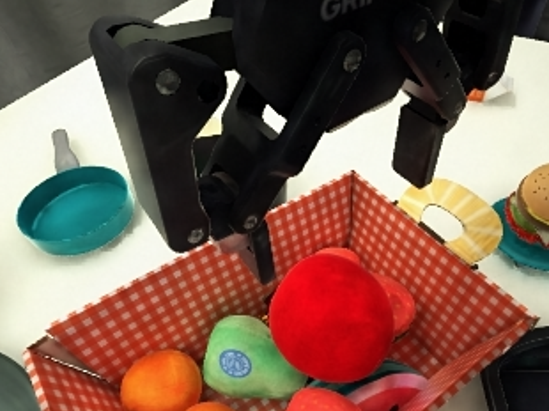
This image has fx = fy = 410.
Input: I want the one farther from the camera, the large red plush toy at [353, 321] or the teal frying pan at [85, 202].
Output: The teal frying pan
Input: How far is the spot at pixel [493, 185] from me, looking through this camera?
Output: About 0.455 m
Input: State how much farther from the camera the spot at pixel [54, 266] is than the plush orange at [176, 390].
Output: About 0.153 m
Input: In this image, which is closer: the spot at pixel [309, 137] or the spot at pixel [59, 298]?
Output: The spot at pixel [309, 137]
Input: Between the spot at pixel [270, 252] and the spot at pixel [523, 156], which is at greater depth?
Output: The spot at pixel [523, 156]
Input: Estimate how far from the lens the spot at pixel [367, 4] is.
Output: About 0.116 m
